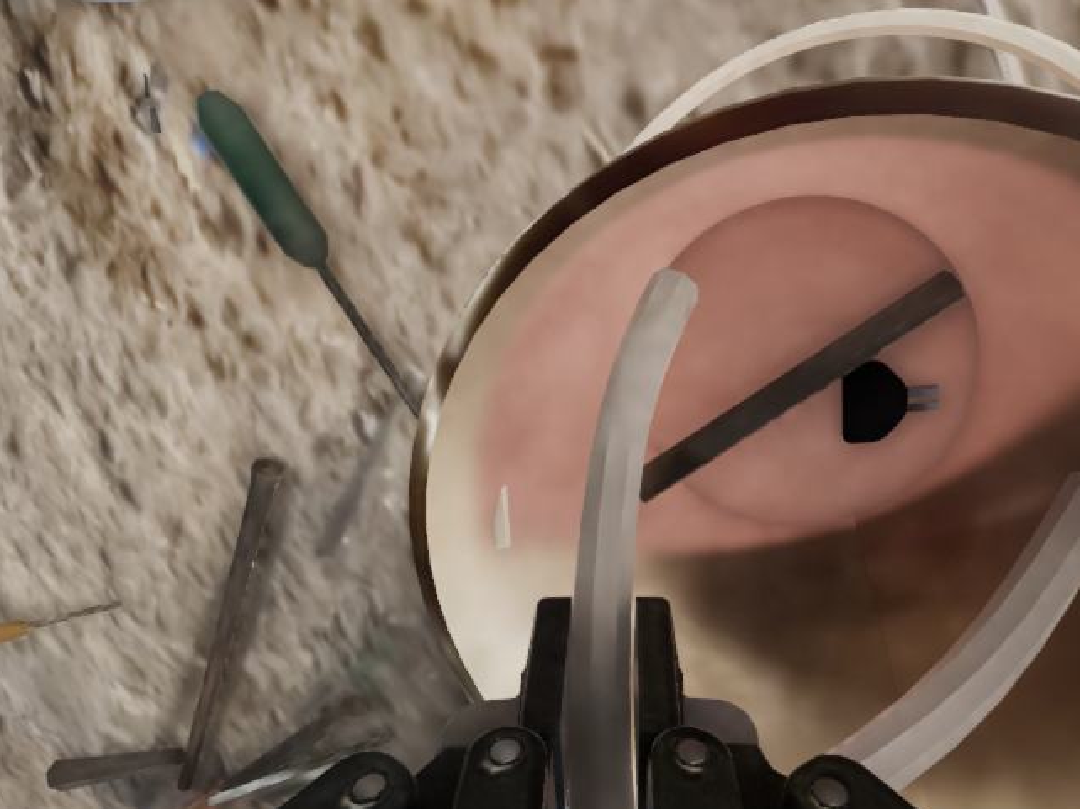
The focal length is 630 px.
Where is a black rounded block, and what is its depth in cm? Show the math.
Position in the image: (872, 416)
Endpoints: (841, 401), (938, 401)
Size in the image = 938 - 841 = 97 px
Actual size ~ 4.3 cm
Depth = focal length * actual size / size in the image = 630 * 4.3 / 97 = 27.9 cm
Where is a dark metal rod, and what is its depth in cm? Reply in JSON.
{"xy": [221, 646], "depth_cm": 50.3}
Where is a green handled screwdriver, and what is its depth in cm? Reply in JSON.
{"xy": [264, 197], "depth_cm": 33.5}
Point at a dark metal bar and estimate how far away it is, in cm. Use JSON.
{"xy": [847, 350], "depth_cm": 27.8}
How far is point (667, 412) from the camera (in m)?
0.338
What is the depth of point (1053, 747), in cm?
18.1
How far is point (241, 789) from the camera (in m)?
0.560
